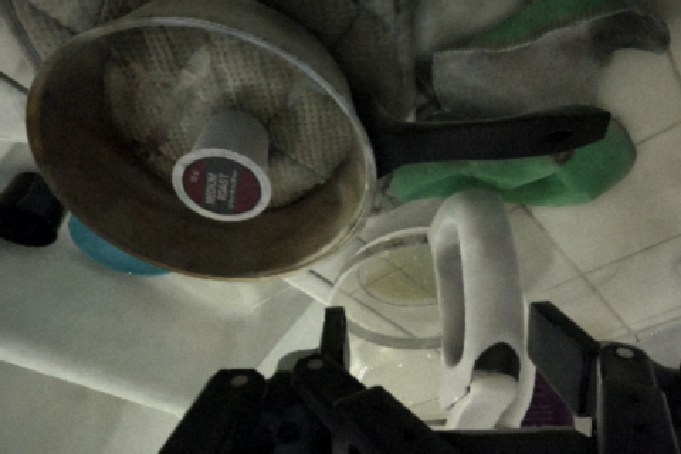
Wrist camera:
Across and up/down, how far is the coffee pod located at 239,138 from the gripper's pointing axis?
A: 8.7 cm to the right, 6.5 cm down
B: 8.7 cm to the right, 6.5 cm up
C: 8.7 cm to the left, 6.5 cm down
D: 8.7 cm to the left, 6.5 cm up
D
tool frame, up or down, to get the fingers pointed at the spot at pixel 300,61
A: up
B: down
A
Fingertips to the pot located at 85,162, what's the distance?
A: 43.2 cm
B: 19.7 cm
B
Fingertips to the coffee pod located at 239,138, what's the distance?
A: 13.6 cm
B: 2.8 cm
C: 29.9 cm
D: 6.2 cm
A
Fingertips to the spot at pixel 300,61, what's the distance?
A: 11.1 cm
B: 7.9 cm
A
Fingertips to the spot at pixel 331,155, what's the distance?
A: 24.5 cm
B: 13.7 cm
B
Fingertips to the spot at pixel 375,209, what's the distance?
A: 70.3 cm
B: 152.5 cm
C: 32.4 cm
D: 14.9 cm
D
